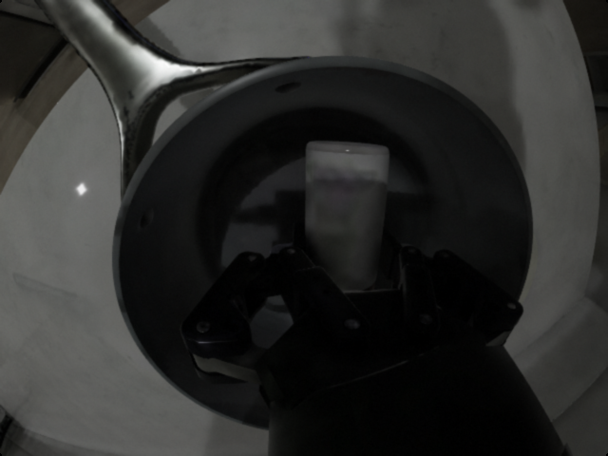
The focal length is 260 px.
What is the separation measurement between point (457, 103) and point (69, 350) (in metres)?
0.516

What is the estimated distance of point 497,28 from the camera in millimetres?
149

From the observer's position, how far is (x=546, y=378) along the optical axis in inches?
9.84

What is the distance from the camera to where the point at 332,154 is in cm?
11.9

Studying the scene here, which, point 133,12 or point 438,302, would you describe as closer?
point 438,302

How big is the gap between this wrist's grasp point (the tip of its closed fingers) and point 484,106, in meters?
0.181

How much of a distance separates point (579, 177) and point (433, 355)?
0.403 m

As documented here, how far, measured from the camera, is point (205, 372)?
0.263ft

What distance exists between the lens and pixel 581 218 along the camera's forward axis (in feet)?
0.768

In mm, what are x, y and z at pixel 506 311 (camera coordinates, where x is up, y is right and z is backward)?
(-34, 84, -81)

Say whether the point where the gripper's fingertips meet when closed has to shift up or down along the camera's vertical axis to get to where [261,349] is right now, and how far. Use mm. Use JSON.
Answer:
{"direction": "down", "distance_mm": 37}

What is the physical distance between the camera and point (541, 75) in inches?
6.48

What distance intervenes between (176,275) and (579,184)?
479 mm

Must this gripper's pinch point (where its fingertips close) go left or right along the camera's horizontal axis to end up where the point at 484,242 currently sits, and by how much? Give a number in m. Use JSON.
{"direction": "right", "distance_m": 0.085}

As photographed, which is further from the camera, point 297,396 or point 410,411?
point 297,396

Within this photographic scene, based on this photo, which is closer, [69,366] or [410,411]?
[410,411]

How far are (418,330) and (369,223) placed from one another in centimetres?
6.8

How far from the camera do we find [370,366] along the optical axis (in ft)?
0.223

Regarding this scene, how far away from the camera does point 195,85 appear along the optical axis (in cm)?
7.4

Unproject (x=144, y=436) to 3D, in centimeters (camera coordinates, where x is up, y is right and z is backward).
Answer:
(-45.0, -34.3, -35.8)

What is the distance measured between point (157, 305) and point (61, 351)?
386mm

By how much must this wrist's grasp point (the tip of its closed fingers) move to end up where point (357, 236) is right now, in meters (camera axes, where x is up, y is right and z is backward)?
(-0.001, 0.004, 0.043)

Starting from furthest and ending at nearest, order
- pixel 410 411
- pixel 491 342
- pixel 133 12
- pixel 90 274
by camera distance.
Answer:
1. pixel 133 12
2. pixel 90 274
3. pixel 491 342
4. pixel 410 411

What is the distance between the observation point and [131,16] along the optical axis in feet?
2.531

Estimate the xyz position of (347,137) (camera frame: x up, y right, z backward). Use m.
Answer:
(0.063, 0.030, -0.172)

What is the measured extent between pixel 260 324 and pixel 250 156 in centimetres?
13.8

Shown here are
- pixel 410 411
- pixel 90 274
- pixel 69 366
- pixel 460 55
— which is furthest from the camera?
pixel 69 366
